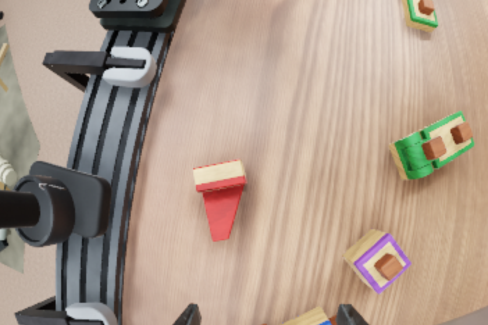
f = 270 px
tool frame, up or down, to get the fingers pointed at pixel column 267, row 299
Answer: down
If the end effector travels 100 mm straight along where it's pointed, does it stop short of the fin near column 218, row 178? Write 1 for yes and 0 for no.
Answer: 0
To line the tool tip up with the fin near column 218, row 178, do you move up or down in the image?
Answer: up
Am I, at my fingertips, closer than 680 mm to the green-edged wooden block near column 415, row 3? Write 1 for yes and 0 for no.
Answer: 1
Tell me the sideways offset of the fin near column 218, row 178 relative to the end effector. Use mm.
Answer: 31 mm left
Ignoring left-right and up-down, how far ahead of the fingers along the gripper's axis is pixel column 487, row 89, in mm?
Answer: ~156 mm
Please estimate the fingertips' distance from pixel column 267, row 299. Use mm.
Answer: ~89 mm
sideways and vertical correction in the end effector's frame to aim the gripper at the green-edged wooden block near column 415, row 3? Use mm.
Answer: 145 mm right, 158 mm up
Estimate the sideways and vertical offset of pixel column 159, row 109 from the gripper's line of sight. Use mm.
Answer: 87 mm left, 61 mm up
